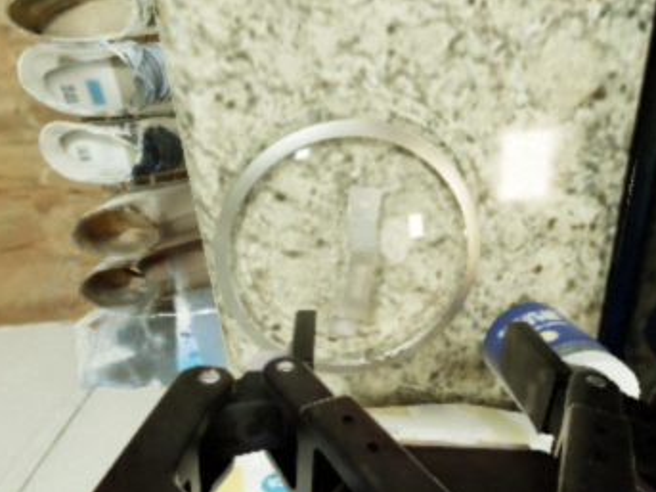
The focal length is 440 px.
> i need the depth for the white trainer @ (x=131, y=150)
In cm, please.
64.2 cm.
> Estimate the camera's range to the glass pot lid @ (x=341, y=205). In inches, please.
10.7 in.
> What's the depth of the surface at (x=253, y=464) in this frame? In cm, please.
28.5 cm.
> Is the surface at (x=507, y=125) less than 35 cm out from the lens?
Yep.
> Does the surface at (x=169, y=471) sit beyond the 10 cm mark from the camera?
Nope.
